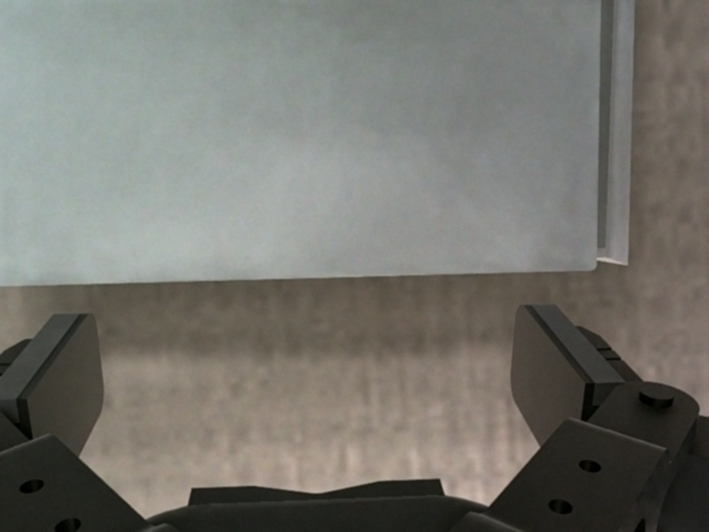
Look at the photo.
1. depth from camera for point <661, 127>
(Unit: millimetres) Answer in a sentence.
In camera coordinates, point <661, 127> has a depth of 179 mm.
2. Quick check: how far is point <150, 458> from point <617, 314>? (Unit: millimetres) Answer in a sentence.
distance from point <150, 458> to point <617, 314> is roughly 122 mm
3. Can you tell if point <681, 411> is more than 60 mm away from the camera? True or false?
True.
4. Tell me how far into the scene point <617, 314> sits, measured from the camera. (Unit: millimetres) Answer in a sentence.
The z-distance from the camera to point <617, 314> is 182 mm.
